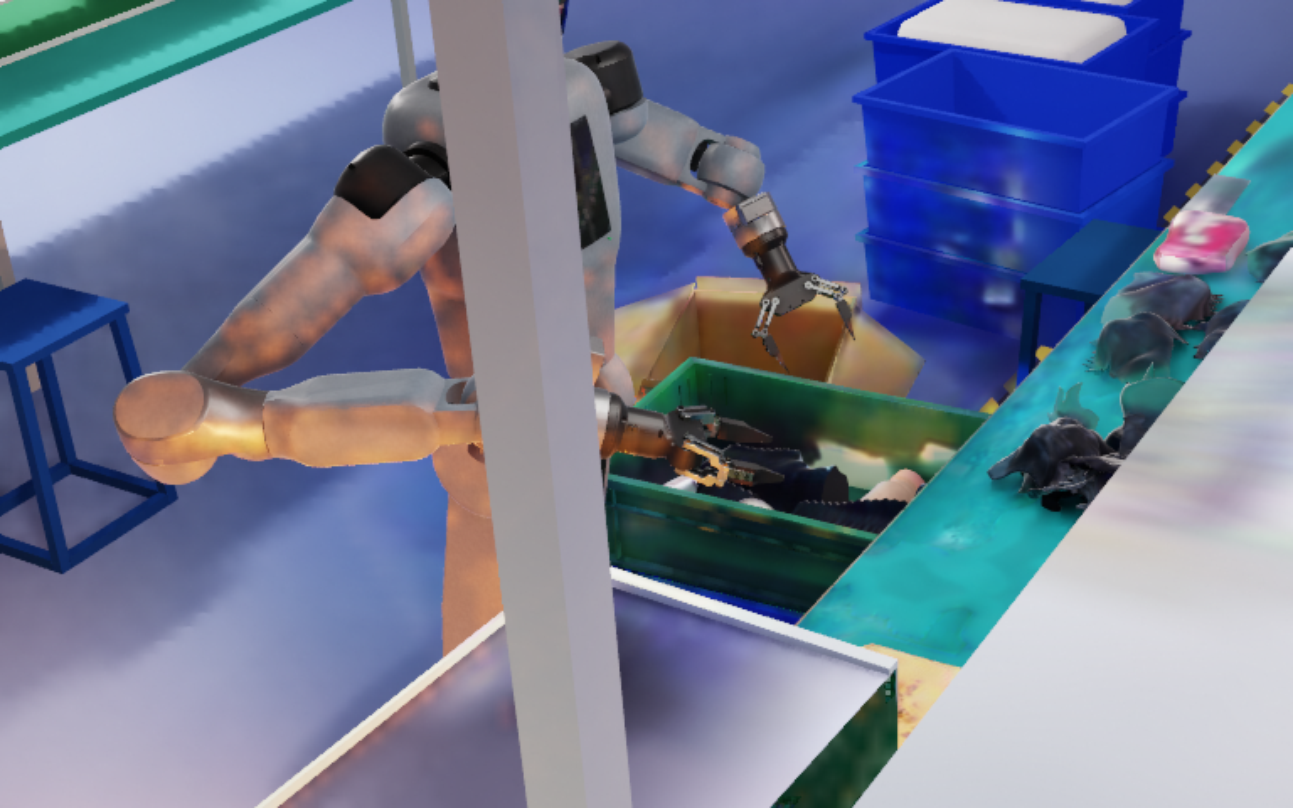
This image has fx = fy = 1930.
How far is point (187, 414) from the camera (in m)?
1.96
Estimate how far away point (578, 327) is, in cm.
81.7
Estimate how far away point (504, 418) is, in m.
0.82
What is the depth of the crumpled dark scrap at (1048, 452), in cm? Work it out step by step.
Physical size ~ 13.9 cm
Edges: (992, 479), (1094, 431)
Apparent size = sqrt((1094 - 992)**2 + (479 - 431)**2) = 113 px
Distance = focal length * physical size / apparent size = 1930 * 13.9 / 113 = 237.4 cm
